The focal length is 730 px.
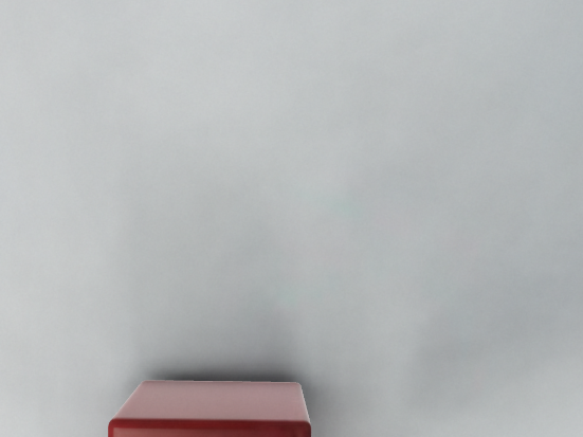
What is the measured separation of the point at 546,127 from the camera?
227 mm

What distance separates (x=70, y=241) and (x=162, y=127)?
0.045 metres

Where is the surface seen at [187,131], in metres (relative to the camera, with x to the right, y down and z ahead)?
(-0.032, -0.026, 0.223)

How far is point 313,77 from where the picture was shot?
8.87 inches

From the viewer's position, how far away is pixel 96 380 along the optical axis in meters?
0.220

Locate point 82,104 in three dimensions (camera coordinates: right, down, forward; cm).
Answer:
(-6.3, -3.4, 22.2)

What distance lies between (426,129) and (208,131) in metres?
0.066

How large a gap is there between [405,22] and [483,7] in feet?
0.076

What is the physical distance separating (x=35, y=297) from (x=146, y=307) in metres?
0.034

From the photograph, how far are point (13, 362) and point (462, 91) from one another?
0.525 feet

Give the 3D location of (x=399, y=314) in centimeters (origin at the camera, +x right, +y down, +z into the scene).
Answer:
(3.3, 3.0, 22.5)

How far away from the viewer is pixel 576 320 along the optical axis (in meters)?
0.227

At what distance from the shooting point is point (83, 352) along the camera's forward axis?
22.0 cm

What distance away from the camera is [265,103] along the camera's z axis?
22.4cm

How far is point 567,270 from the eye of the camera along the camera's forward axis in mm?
227

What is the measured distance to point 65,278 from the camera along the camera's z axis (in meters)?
0.220

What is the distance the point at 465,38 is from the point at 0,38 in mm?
139

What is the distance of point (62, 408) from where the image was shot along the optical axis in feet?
0.719
